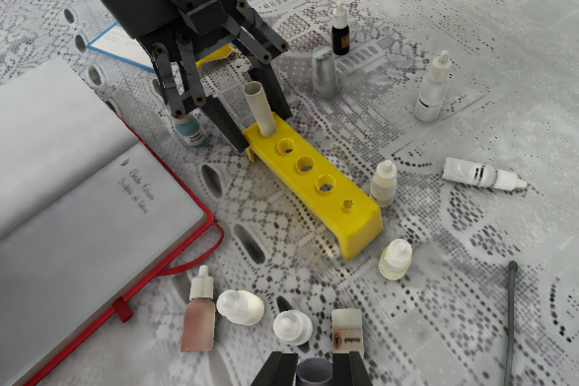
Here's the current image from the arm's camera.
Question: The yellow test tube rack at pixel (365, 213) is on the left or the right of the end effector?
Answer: Right

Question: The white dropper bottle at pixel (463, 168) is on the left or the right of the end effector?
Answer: Right

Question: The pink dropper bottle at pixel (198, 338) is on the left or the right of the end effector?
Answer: Left

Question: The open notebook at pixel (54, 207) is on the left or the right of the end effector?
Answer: Left

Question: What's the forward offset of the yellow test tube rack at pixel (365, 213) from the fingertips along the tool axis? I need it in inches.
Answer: Around 4.0 inches

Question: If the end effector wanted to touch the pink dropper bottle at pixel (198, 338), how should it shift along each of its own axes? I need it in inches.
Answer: 3.7 inches left / 0.8 inches down / 4.1 inches forward

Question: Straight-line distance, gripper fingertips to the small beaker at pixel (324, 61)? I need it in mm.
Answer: Around 293 millimeters

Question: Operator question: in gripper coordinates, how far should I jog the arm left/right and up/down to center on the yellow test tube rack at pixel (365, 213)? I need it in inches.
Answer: 1.4 inches right / 3.0 inches up

